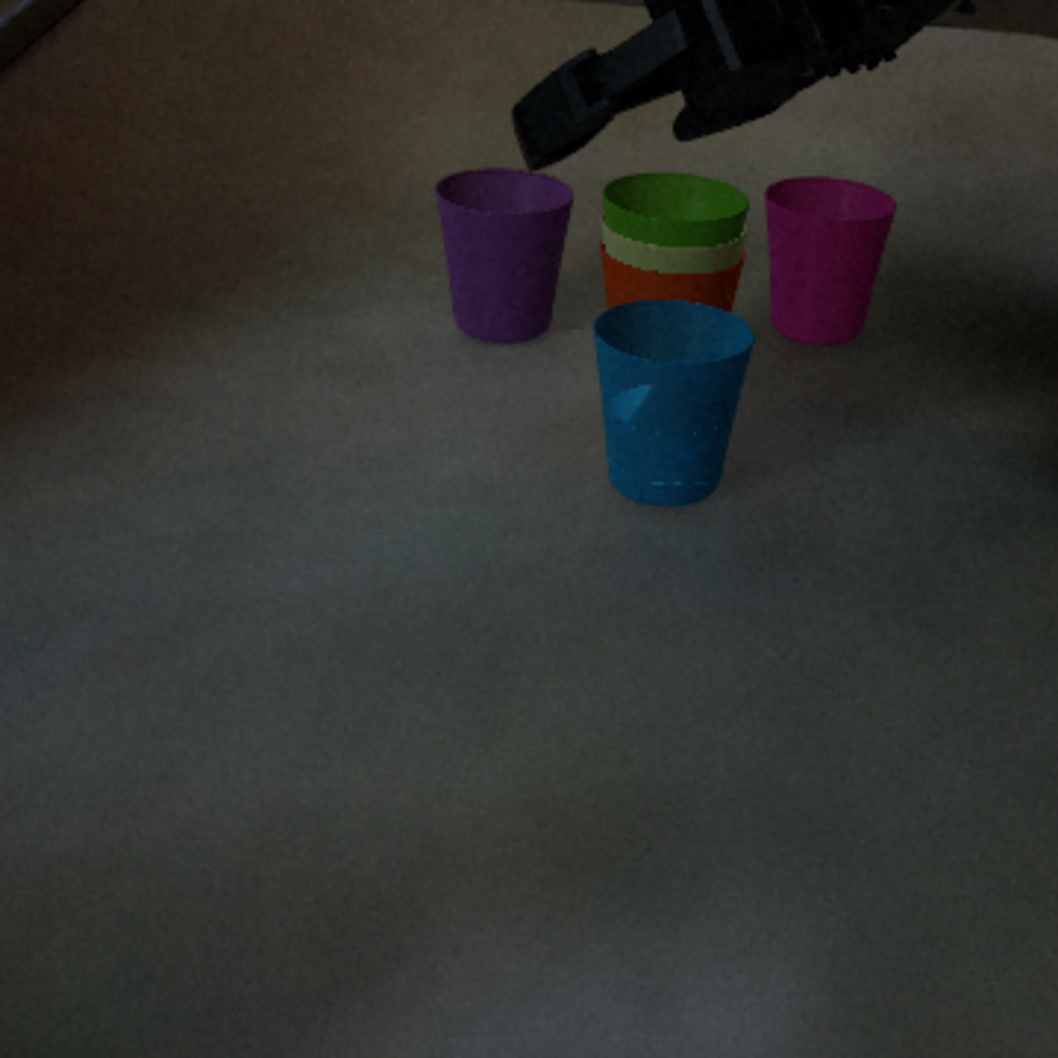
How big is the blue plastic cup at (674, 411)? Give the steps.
Actual span ≈ 10.6 cm
Opposite edges: (674, 299), (674, 504)
Apparent span = 504 - 299 = 205 px
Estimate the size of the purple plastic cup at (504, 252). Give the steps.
Actual span ≈ 10.8 cm
Opposite edges: (504, 168), (504, 343)
Apparent span = 343 - 168 = 175 px
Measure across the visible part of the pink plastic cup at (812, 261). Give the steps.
Actual span ≈ 6.6 cm
Opposite edges: (769, 261), (880, 261)
Apparent span = 880 - 769 = 111 px
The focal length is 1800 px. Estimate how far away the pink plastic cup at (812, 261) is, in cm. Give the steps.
Distance = focal length * actual span / apparent span = 1800 * 6.6 / 111 = 107.0 cm
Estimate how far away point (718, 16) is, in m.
0.771
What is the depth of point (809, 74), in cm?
82.6
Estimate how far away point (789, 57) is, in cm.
78.4
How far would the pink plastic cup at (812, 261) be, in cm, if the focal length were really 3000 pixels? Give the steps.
Distance = focal length * actual span / apparent span = 3000 * 6.6 / 111 = 178.4 cm
